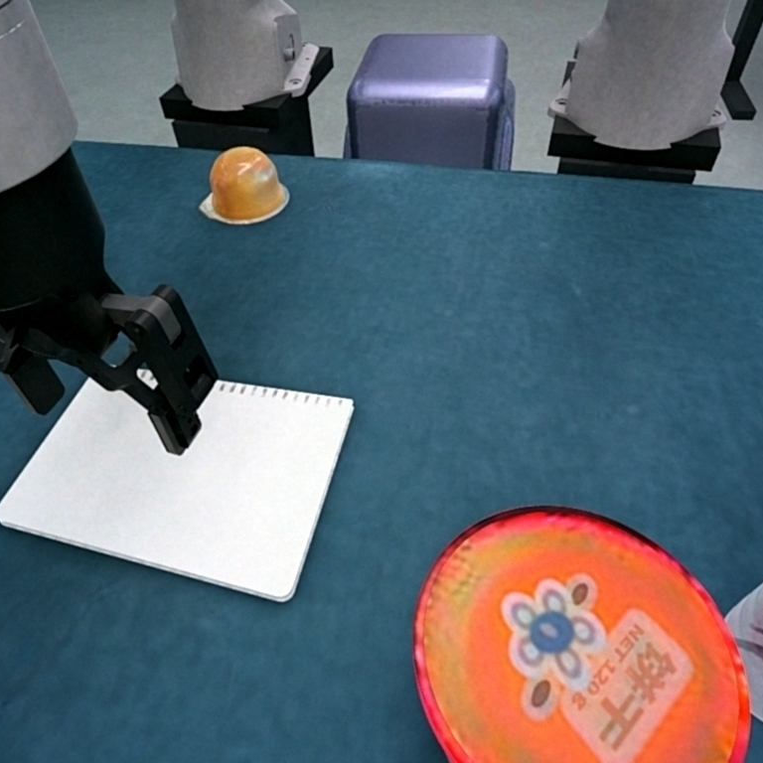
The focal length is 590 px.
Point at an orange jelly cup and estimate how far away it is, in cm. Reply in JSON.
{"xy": [238, 185], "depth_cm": 59.2}
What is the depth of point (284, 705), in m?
0.310
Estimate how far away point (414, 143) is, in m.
0.793
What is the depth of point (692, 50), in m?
0.566
